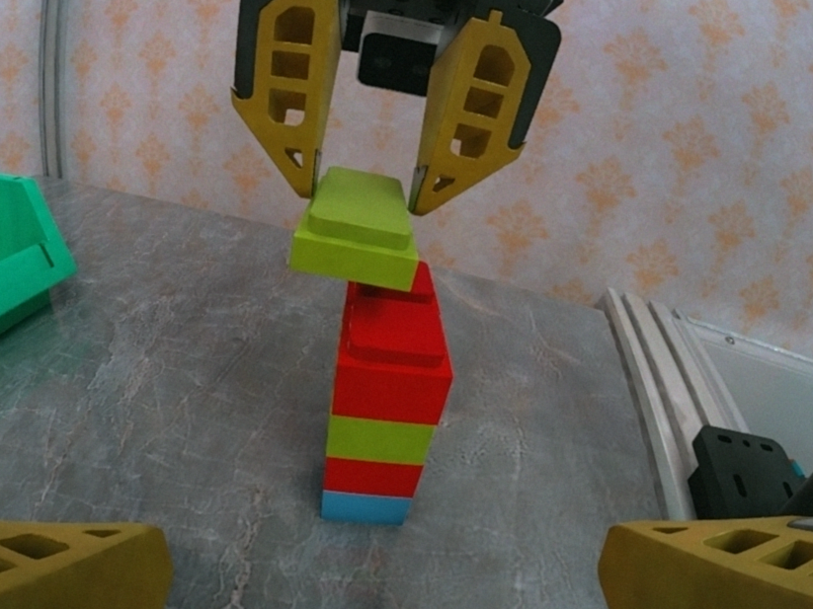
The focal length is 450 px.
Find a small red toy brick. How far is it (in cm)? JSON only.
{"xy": [380, 377], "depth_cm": 11.7}
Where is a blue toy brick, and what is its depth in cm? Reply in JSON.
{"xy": [381, 513], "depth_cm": 14.9}
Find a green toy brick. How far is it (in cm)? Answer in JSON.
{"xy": [379, 448], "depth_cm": 13.1}
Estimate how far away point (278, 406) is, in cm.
20.2
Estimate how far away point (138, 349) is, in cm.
21.7
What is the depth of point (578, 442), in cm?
20.6
